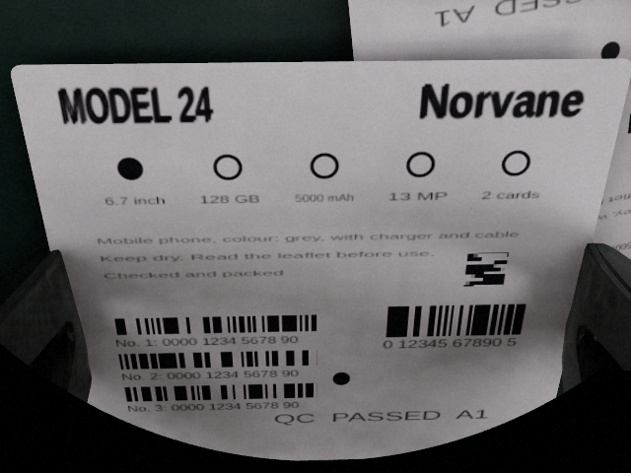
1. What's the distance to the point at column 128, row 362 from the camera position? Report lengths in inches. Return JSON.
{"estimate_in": 4.7}
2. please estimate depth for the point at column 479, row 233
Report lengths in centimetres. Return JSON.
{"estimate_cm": 10.8}
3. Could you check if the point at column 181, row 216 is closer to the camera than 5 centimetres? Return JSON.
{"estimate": false}
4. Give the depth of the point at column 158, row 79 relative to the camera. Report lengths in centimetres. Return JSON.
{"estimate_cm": 9.4}
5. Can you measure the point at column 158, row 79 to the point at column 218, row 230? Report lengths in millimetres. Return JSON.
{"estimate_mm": 23}
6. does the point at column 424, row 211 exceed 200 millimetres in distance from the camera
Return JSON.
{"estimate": false}
